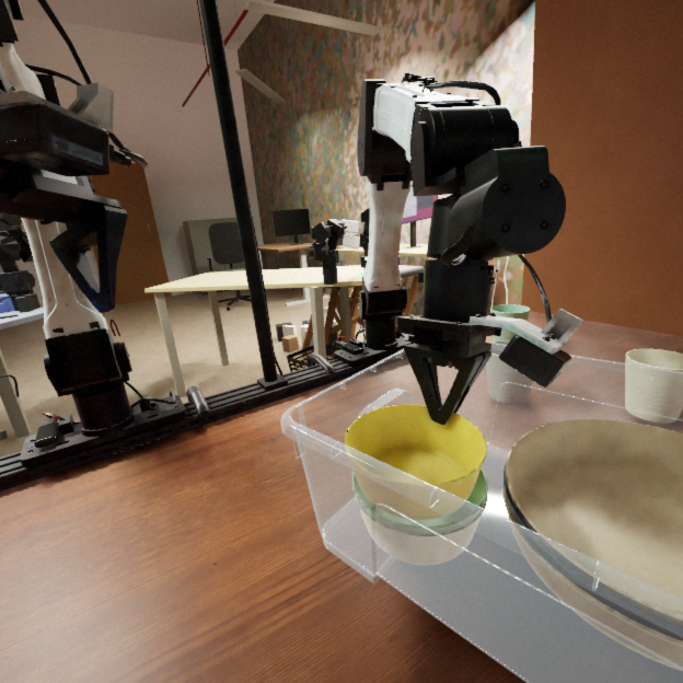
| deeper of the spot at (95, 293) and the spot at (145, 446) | the spot at (145, 446) |
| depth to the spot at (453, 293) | 12.5 inches |
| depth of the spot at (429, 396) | 14.1 inches |
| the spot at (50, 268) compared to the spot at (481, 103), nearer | the spot at (481, 103) |
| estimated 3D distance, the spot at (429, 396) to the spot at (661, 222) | 30.4 inches |
